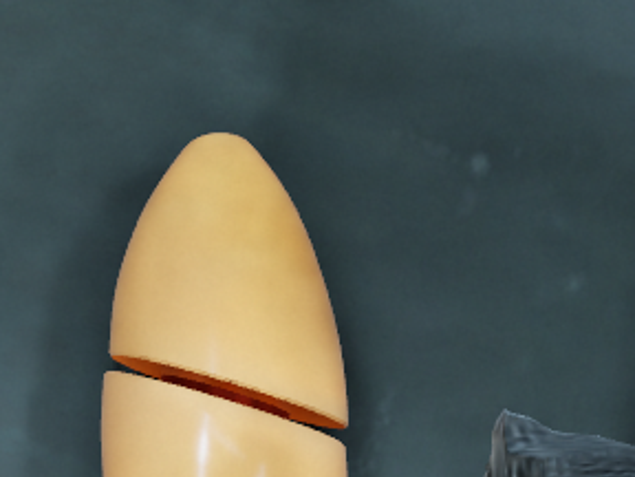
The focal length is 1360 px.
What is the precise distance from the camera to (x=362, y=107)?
9.32 inches

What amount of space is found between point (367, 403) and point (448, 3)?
0.242 feet

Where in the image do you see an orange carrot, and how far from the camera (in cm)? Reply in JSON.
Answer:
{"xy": [219, 469], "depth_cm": 17.6}

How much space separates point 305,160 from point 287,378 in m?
0.058

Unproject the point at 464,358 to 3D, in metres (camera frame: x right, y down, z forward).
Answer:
(0.023, 0.020, 0.224)

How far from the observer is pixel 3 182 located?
22.2cm

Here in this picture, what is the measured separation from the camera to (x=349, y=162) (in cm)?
23.3

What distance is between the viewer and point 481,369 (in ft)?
0.736

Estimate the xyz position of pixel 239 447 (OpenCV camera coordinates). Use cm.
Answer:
(-1.0, 2.7, 17.8)

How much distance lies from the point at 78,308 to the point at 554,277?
0.079 metres

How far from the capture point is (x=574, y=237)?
0.234m

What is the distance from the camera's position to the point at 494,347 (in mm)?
226

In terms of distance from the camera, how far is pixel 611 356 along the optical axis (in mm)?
228

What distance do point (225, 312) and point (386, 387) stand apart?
4.5 cm

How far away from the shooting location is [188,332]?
184mm
